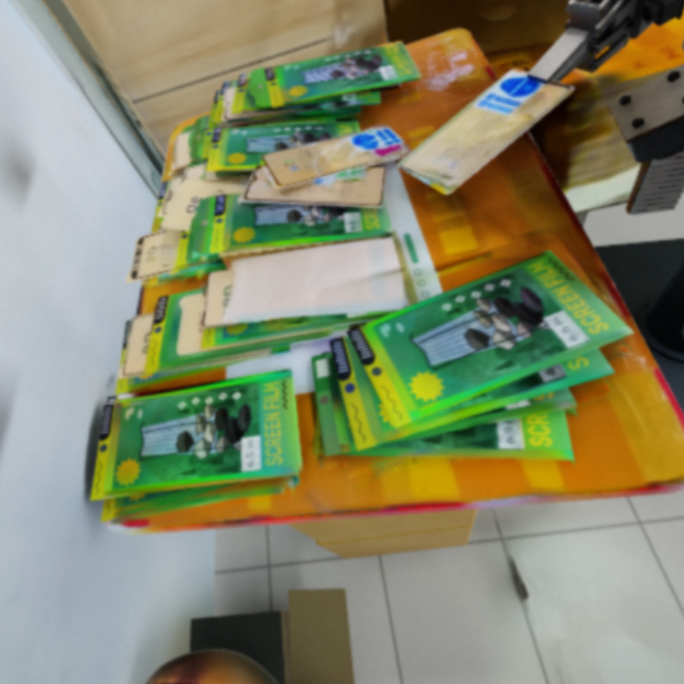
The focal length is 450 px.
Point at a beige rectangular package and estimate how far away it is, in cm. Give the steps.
Location: (491, 119)
Edge pixels: (421, 180), (539, 82)
Span in pixels = √((539 - 421)² + (180 - 82)²) = 153 px
True span ≈ 15.8 cm
Depth = focal length × true span / span in pixels = 450 × 15.8 / 153 = 46.5 cm
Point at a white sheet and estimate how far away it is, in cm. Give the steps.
Location: (283, 274)
Edge pixels: (229, 292), (400, 273)
Span in pixels = √((400 - 229)² + (292 - 273)²) = 172 px
True span ≈ 17.0 cm
Depth = focal length × true span / span in pixels = 450 × 17.0 / 172 = 44.5 cm
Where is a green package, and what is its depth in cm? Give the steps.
Location: (257, 409)
Edge pixels: (185, 390), (197, 486)
Span in pixels = √((197 - 185)² + (486 - 390)²) = 97 px
True span ≈ 8.9 cm
Depth = focal length × true span / span in pixels = 450 × 8.9 / 97 = 41.3 cm
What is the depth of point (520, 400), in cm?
32.1
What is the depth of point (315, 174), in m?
0.501
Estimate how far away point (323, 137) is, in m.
0.557
